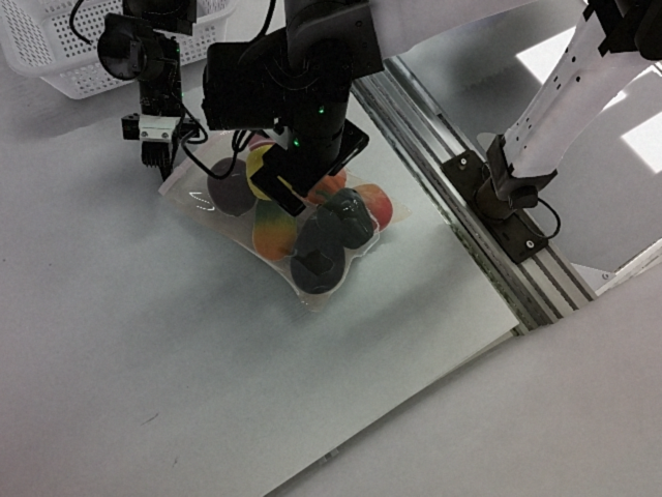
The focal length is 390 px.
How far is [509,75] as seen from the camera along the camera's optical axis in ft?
2.480

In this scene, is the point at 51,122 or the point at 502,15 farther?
the point at 502,15

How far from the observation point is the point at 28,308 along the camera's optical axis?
1.783ft

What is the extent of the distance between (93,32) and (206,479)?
0.765 metres

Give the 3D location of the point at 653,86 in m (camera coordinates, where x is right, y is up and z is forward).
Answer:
(0.640, 0.322, 0.772)

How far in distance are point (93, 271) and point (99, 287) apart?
0.087ft

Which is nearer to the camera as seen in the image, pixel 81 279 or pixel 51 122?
pixel 81 279

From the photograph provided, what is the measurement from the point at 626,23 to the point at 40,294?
72.0cm

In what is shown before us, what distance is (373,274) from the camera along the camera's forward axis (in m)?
0.596

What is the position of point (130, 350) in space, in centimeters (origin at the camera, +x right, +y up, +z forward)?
(-27.5, -14.0, 53.4)

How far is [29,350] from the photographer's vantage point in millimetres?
525

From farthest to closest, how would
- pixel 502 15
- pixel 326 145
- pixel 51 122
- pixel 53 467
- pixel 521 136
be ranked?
pixel 502 15 → pixel 51 122 → pixel 53 467 → pixel 521 136 → pixel 326 145

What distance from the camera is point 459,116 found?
71.3 centimetres

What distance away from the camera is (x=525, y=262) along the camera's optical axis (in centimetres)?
60.5

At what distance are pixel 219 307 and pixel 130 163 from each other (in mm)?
286

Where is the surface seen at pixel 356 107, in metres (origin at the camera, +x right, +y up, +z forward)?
(0.046, 0.255, 0.702)

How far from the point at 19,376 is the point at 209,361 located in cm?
24.5

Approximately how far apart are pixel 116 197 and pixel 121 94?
0.200m

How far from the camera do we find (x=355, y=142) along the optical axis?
1.435 feet

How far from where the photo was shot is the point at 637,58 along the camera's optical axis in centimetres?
31.1

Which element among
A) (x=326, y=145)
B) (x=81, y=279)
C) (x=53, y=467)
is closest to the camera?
(x=326, y=145)

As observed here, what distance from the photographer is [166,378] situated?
20.67 inches

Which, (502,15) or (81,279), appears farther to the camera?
(502,15)
